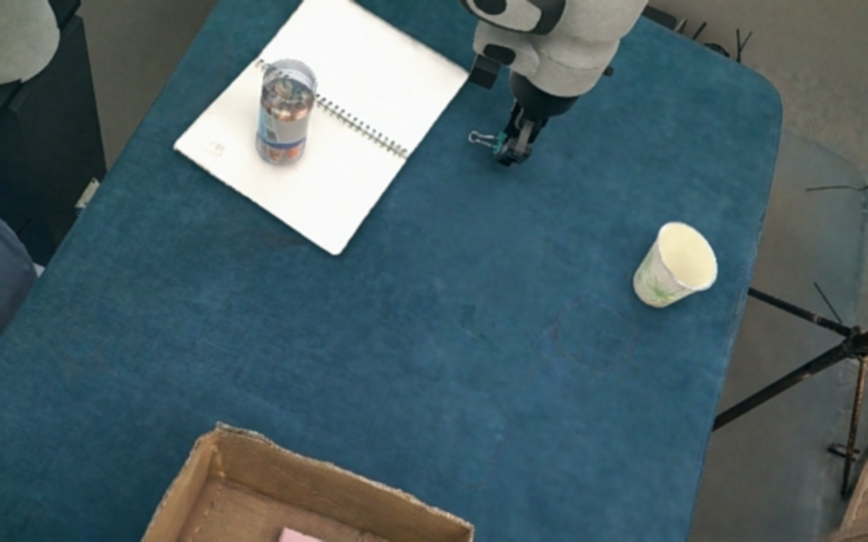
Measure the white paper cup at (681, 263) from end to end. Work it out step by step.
True size ≈ 9.8 cm
Edges: (657, 307), (699, 233)
Apparent size = √((699 - 657)² + (307 - 233)²) = 85 px
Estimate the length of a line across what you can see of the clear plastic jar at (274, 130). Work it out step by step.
True size ≈ 5.1 cm
Edges: (257, 127), (306, 136)
Apparent size = √((306 - 257)² + (136 - 127)²) = 50 px
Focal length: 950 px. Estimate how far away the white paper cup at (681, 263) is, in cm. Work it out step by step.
Distance = focal length × true size / apparent size = 950 × 9.8 / 85 = 109.5 cm
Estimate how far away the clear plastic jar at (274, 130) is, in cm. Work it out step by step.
Distance = focal length × true size / apparent size = 950 × 5.1 / 50 = 96.9 cm
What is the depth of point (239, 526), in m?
0.88
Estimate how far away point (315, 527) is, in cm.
89.1
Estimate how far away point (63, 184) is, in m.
1.22
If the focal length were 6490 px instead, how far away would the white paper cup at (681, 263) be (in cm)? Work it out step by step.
Distance = focal length × true size / apparent size = 6490 × 9.8 / 85 = 748.3 cm
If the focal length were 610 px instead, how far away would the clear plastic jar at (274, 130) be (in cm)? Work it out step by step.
Distance = focal length × true size / apparent size = 610 × 5.1 / 50 = 62.2 cm
